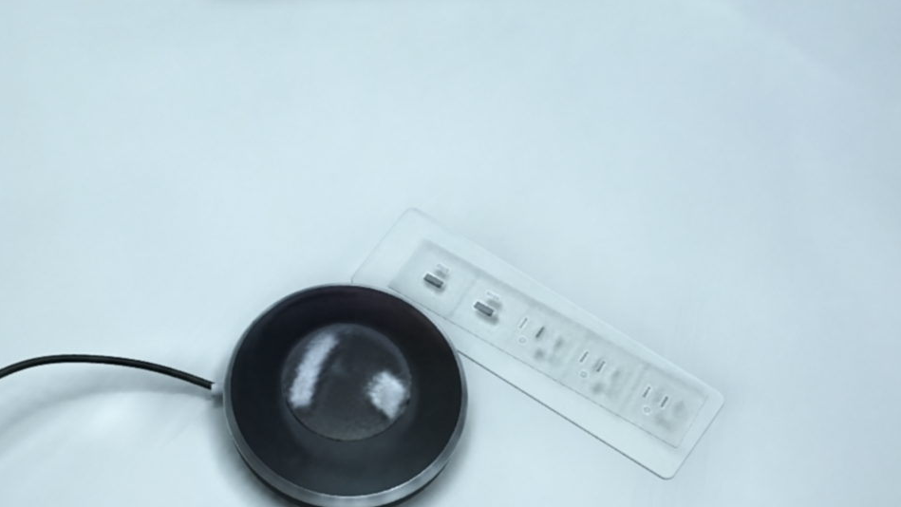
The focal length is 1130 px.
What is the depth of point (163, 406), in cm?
65.7
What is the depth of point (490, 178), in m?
0.750
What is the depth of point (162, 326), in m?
0.685
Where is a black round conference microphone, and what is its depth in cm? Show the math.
Position in the image: (305, 378)
Endpoints: (223, 399), (468, 399)
Span in the image = 468 - 223 = 245 px
Actual span ≈ 13.6 cm
Depth = focal length · actual span / span in the image = 1130 · 13.6 / 245 = 62.7 cm
